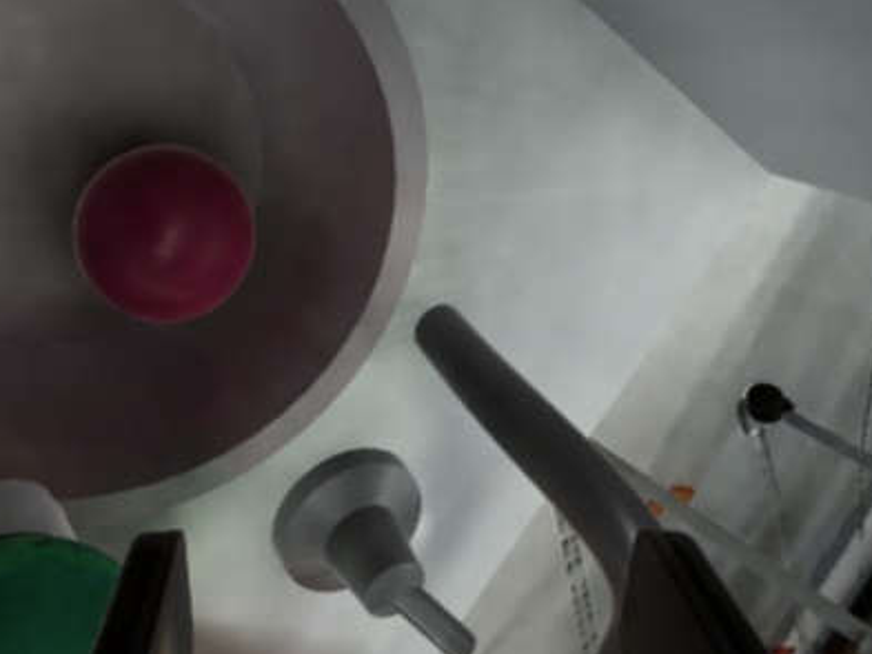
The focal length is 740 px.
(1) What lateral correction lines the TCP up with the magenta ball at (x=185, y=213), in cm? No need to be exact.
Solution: 5 centimeters left.
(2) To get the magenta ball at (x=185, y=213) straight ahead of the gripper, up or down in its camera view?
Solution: Up.
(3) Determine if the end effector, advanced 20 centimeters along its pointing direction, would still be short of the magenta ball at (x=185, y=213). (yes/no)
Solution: No.
